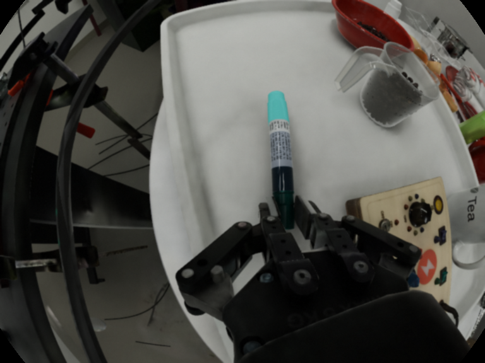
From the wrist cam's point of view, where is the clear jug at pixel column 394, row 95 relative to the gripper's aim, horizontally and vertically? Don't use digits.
One hundred twenty-three millimetres right, one hundred twelve millimetres up
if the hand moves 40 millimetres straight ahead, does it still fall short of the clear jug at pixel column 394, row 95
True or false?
False
